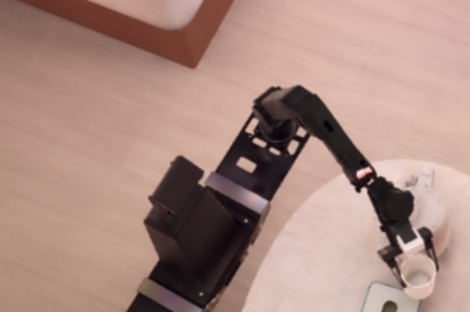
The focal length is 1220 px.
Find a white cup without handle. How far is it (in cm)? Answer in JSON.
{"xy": [417, 274], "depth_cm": 259.5}
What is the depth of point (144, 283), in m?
2.791
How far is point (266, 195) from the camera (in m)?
2.871
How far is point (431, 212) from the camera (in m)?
2.599
